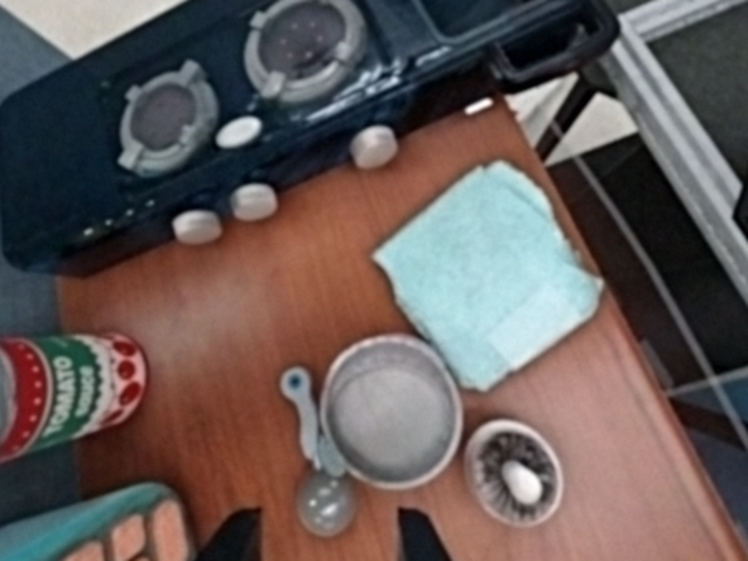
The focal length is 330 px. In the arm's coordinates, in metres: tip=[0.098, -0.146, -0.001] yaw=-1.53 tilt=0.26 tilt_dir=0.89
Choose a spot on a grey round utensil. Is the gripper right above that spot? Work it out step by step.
Grey round utensil: at (325, 492)
Going straight down, the gripper lands at: (367, 450)
Gap right in the picture ≈ -0.021 m
Gap up in the picture ≈ -0.016 m
Picture right, in the arm's axes = (cos(yaw), sin(yaw)) = (cos(-1.53), sin(-1.53)) = (0.041, -0.999)
Picture up, in the arm's axes = (-sin(yaw), cos(yaw)) = (0.999, 0.041)
Move = gap right × picture right + gap up × picture up = -0.021 × (0.041, -0.999) + (-0.016) × (0.999, 0.041) = (-0.017, 0.020) m
New position = tip + move = (0.098, -0.146) + (-0.017, 0.020) = (0.081, -0.126) m
Distance to move = √((-0.017)² + 0.020²) = 0.026 m
Lined up (within 0.02 m)? 0.026 ≥ 0.02, so no
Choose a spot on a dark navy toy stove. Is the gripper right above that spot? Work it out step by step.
Dark navy toy stove: at (452, 0)
Going straight down, the gripper lands at: (367, 450)
Gap right in the picture ≈ 0.066 m
Gap up in the picture ≈ 0.303 m
Picture right, in the arm's axes = (cos(yaw), sin(yaw)) = (cos(-1.53), sin(-1.53)) = (0.041, -0.999)
Picture up, in the arm's axes = (-sin(yaw), cos(yaw)) = (0.999, 0.041)
Move = gap right × picture right + gap up × picture up = 0.066 × (0.041, -0.999) + 0.303 × (0.999, 0.041) = (0.305, -0.054) m
New position = tip + move = (0.098, -0.146) + (0.305, -0.054) = (0.403, -0.200) m
Distance to move = √(0.305² + (-0.054)²) = 0.310 m
Lined up (within 0.02 m)? 0.310 ≥ 0.02, so no
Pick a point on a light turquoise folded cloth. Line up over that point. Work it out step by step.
Light turquoise folded cloth: at (485, 277)
Going straight down, the gripper lands at: (367, 450)
Gap right in the picture ≈ 0.075 m
Gap up in the picture ≈ 0.105 m
Picture right, in the arm's axes = (cos(yaw), sin(yaw)) = (cos(-1.53), sin(-1.53)) = (0.041, -0.999)
Picture up, in the arm's axes = (-sin(yaw), cos(yaw)) = (0.999, 0.041)
Move = gap right × picture right + gap up × picture up = 0.075 × (0.041, -0.999) + 0.105 × (0.999, 0.041) = (0.108, -0.071) m
New position = tip + move = (0.098, -0.146) + (0.108, -0.071) = (0.206, -0.217) m
Distance to move = √(0.108² + (-0.071)²) = 0.129 m
Lined up already (within 0.02 m)? 0.129 ≥ 0.02, so no
